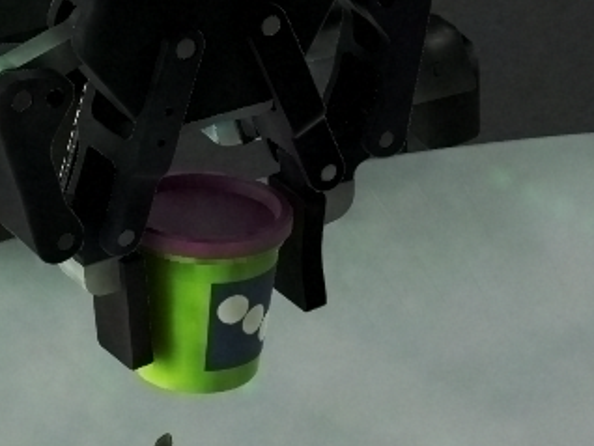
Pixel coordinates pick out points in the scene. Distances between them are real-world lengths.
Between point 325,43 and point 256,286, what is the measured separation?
9.00 inches

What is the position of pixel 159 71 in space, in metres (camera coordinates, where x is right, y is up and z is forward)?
(-0.037, 0.041, 0.893)

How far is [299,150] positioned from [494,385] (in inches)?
5.02

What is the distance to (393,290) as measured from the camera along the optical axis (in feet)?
3.53

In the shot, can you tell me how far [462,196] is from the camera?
1131mm

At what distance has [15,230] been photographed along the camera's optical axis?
90.8cm

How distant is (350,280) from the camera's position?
1082mm

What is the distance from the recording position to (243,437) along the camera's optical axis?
1.00m

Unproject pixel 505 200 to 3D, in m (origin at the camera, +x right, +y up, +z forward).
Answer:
(0.070, 0.008, 1.127)

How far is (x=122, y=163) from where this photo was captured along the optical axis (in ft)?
2.97

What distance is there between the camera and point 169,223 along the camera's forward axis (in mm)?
938

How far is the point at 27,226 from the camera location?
2.936 feet

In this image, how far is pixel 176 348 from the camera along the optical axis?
93.9 centimetres

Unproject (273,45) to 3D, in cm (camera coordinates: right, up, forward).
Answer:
(-0.6, 4.8, 90.8)
